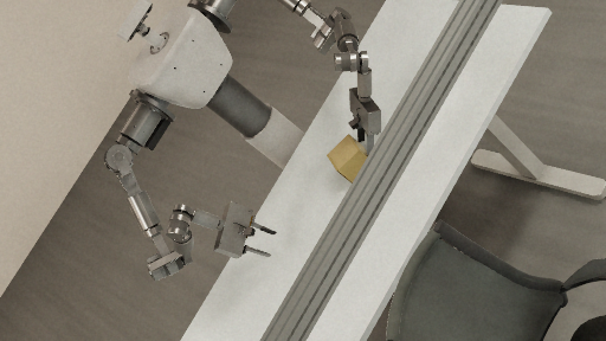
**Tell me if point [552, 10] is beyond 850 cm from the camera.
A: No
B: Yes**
A

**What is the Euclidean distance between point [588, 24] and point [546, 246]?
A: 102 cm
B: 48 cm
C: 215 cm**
A

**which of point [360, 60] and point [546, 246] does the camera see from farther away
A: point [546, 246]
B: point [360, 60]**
A

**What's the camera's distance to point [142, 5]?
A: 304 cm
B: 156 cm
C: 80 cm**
A

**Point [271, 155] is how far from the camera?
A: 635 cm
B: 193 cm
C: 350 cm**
C

